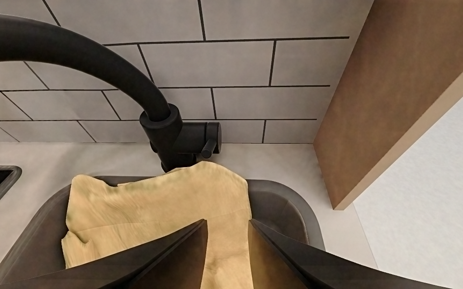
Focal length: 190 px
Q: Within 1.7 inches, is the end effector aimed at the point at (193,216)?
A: no
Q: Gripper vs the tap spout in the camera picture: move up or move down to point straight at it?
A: up
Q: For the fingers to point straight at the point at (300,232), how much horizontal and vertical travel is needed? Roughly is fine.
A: right: 2 inches; down: 2 inches
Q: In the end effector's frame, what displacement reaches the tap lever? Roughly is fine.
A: left: 1 inch; up: 0 inches; forward: 3 inches
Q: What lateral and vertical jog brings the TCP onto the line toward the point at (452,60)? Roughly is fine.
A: right: 3 inches; up: 3 inches
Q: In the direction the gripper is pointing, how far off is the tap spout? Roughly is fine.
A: 1 inch
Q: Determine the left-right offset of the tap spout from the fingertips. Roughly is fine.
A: left: 3 inches
